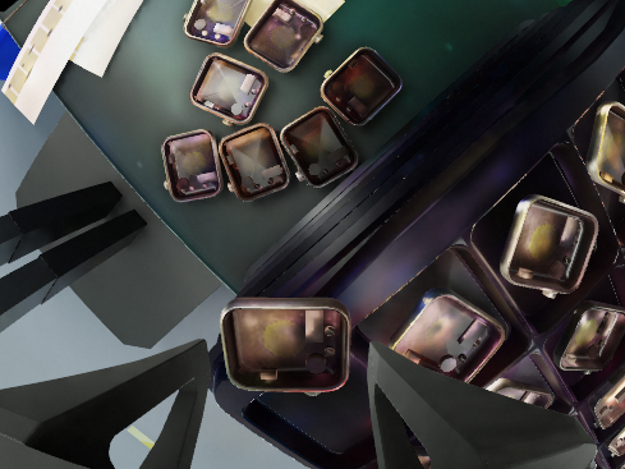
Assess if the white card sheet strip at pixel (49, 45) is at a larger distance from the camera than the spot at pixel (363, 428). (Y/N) Y
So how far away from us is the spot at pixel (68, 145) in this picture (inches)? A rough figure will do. I'd estimate 29 in.
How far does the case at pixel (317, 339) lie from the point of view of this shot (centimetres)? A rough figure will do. It's 12 cm away.
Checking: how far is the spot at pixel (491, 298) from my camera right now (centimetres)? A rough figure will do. Looks like 14 cm.
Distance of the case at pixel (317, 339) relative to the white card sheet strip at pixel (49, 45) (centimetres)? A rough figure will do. Somewhere around 28 cm.
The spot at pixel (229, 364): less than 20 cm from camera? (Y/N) Y
